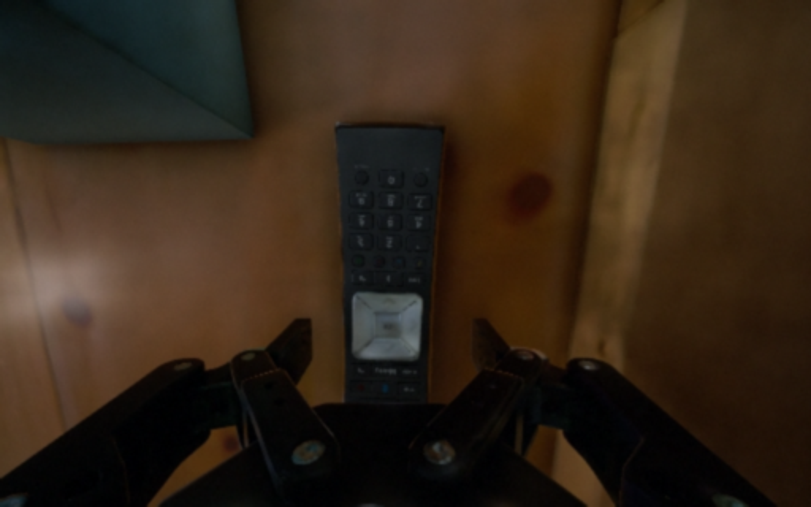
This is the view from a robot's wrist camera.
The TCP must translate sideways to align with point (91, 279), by 17 cm left.
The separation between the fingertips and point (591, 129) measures 15 cm.
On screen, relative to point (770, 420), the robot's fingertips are higher.
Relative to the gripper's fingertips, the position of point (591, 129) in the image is higher.
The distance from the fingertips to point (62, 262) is 19 cm.
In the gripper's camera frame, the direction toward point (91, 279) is up.
